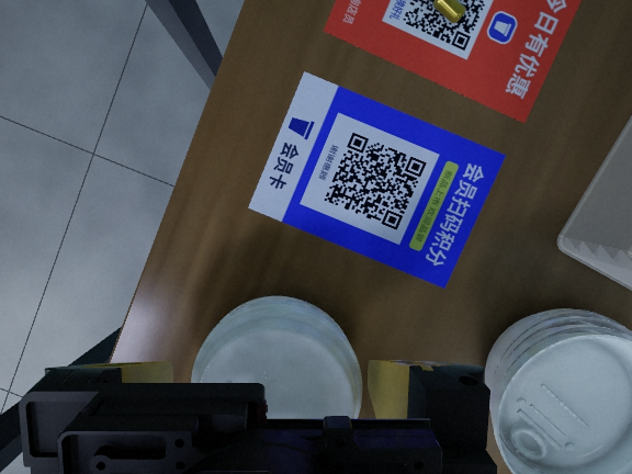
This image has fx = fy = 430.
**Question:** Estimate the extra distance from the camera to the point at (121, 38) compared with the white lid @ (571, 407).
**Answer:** ~100.0 cm

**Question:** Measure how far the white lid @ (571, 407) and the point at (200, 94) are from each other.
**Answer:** ~123.7 cm

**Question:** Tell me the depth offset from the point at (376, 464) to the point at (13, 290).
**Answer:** ~114.9 cm

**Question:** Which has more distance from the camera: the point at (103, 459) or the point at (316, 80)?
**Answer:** the point at (316, 80)

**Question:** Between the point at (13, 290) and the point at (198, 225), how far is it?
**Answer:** ~135.9 cm

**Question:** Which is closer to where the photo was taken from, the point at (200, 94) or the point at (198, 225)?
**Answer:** the point at (198, 225)

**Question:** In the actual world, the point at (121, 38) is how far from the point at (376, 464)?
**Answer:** ~140.9 cm

